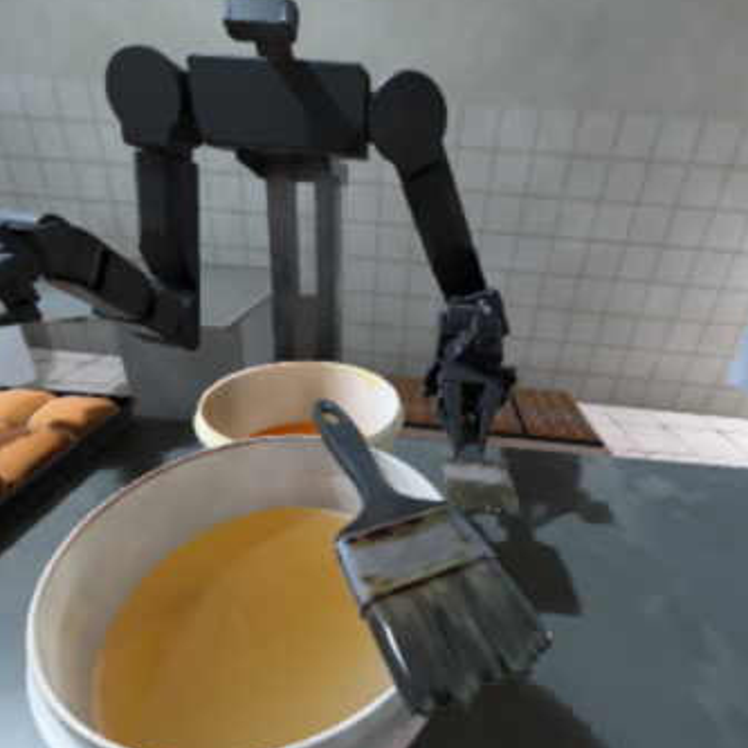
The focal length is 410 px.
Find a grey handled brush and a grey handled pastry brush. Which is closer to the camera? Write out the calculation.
Grey handled brush: pixel (418, 614), depth: about 14.8 cm
Grey handled pastry brush: pixel (475, 479), depth: about 37.5 cm
Depths: 14.8 < 37.5
Closer: grey handled brush
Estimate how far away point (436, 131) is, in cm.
61.7
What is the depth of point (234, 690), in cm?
18.3
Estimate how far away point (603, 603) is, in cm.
38.9
